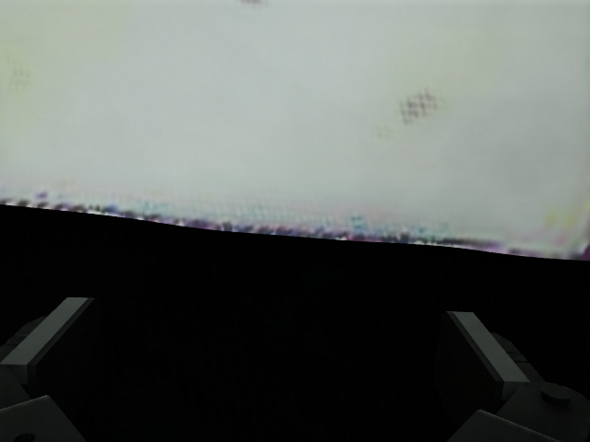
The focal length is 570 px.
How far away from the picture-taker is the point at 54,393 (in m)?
0.114

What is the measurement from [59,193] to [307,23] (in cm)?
8.4

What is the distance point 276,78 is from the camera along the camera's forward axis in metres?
0.159

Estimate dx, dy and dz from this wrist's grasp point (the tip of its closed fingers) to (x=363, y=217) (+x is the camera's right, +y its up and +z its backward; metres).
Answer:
(0.026, 0.030, -0.016)

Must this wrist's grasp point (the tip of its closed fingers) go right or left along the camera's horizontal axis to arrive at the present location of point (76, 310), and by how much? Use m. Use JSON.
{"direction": "left", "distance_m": 0.043}

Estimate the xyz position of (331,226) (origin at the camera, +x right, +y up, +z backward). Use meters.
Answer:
(0.011, -0.002, -0.166)

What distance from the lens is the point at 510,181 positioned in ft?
0.537

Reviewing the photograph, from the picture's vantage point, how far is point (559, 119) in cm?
16.1

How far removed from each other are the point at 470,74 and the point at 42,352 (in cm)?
12.9

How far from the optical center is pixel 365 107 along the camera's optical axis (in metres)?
0.160

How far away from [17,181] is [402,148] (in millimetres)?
109

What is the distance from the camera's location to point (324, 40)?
158 millimetres

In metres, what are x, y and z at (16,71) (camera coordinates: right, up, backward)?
(-0.077, 0.041, -0.157)

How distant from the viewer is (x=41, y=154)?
0.520 feet

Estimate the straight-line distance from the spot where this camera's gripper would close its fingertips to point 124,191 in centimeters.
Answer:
5.8

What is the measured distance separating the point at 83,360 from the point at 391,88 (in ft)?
0.351

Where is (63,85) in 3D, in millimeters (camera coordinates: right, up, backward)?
(-65, 38, -158)

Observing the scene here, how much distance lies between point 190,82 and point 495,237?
0.099 metres

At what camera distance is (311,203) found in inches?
6.50

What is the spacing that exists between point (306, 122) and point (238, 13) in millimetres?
35

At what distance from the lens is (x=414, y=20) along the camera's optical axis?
0.158m
